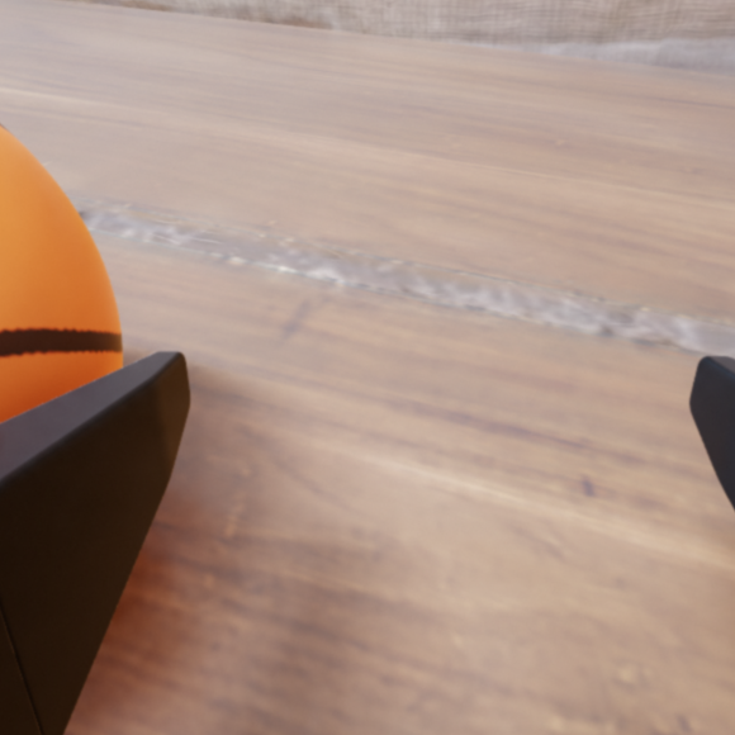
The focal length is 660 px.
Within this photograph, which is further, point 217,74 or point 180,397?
point 217,74

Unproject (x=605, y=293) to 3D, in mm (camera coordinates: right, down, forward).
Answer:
(82, -26, 222)

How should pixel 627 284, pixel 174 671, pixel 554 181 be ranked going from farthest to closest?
pixel 554 181
pixel 627 284
pixel 174 671

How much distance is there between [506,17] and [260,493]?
0.371 m

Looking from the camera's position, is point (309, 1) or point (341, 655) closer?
point (341, 655)

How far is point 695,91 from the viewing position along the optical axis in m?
0.358

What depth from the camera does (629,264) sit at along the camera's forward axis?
0.235m

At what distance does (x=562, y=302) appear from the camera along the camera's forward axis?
0.219 m

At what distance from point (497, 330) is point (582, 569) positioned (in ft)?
0.275

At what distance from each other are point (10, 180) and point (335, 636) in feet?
0.342

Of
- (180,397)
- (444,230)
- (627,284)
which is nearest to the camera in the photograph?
(180,397)

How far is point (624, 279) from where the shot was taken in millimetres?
228

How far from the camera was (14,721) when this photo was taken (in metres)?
0.073

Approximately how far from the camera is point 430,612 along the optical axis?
0.467 feet

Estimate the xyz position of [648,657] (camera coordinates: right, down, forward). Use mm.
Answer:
(57, 58, 134)

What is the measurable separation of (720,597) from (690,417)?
54 mm

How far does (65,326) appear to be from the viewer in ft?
0.345

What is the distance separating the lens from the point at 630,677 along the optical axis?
0.431 ft

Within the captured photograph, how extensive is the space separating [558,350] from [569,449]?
39 millimetres

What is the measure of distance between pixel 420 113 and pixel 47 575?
0.314 metres

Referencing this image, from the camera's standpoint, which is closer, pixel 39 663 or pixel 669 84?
pixel 39 663

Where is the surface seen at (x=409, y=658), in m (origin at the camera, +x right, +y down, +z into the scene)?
(0.009, 0.058, 0.136)

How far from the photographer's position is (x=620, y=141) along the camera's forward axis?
1.021 feet
